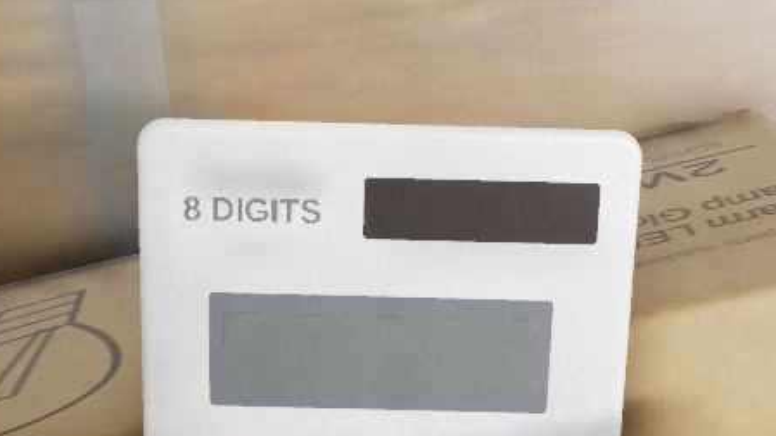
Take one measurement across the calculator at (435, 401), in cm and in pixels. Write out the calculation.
True span ≈ 5.4 cm
Edge pixels: (143, 401), (621, 401)
Span in the image = 621 - 143 = 478 px
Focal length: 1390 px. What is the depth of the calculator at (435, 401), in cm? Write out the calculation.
Depth = focal length · true span / span in the image = 1390 · 5.4 / 478 = 15.7 cm
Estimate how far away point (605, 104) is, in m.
0.243
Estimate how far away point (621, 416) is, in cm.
15.8
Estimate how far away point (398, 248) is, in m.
0.152
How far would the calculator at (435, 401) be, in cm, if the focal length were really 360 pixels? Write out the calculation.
Depth = focal length · true span / span in the image = 360 · 5.4 / 478 = 4.1 cm
